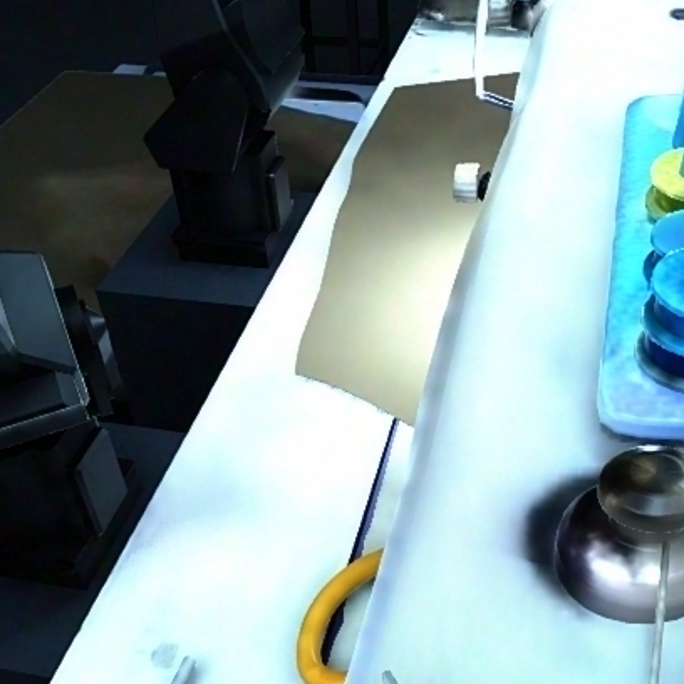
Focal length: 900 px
distance between the orange handled scissors located at <312, 671> and pixel <243, 300> (centimetres) ... 26.6
more distant: the orange handled scissors located at <312, 671> or pixel <243, 300> ... pixel <243, 300>
deeper of pixel <82, 644> and pixel <579, 331> ... pixel <82, 644>
